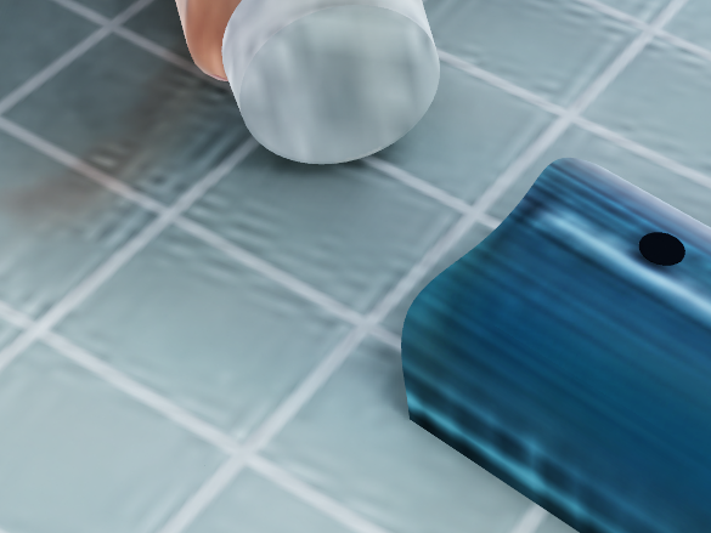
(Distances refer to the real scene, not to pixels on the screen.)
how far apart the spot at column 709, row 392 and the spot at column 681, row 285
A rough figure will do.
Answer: ~2 centimetres
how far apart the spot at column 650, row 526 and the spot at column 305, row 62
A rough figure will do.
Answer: ~11 centimetres
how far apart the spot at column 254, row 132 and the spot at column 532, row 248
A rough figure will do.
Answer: ~7 centimetres
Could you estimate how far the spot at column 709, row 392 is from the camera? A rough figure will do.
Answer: ~28 centimetres
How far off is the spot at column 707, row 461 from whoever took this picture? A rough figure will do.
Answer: ~28 centimetres
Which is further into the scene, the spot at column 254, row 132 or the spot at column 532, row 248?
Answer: the spot at column 254, row 132
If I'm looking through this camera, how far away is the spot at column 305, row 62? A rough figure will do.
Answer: ~34 centimetres
